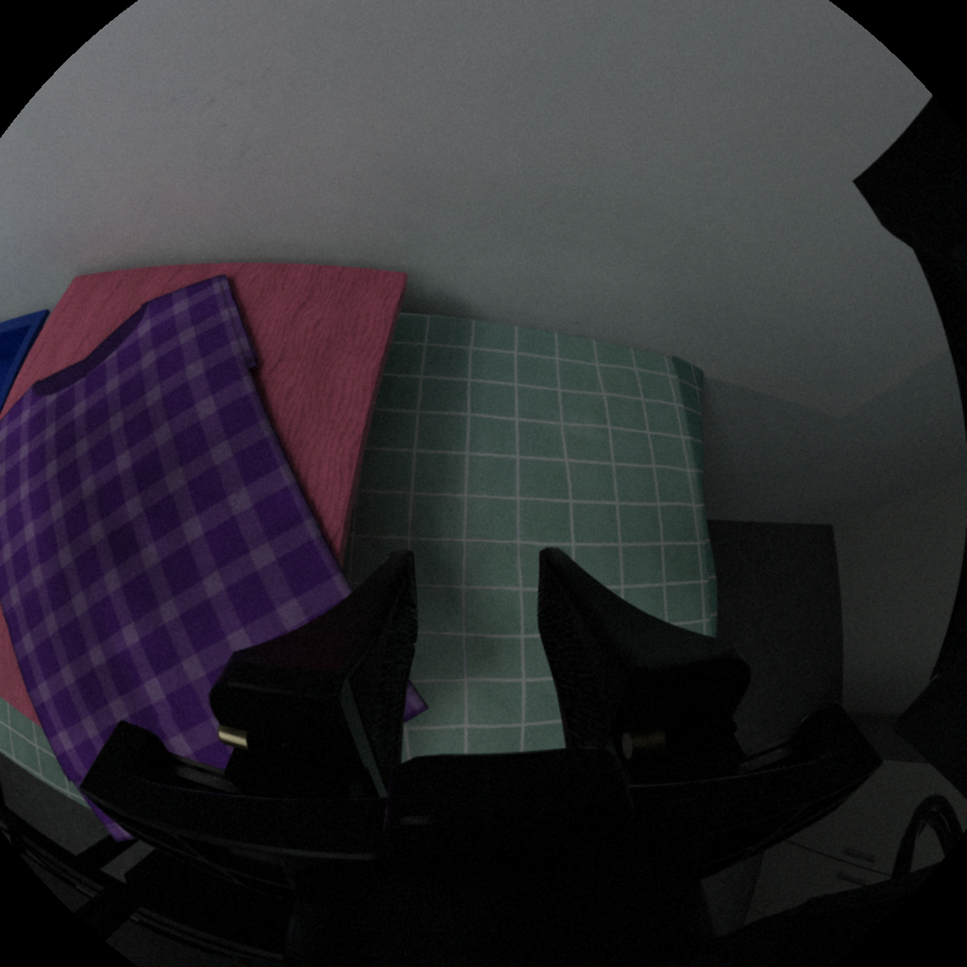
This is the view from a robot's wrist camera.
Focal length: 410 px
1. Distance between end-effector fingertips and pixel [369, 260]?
13.6 in.
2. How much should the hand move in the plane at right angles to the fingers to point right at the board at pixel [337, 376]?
3.8 in left and 1.7 in up.
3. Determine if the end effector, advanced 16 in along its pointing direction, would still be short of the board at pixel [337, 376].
No.
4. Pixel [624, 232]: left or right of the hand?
Right.
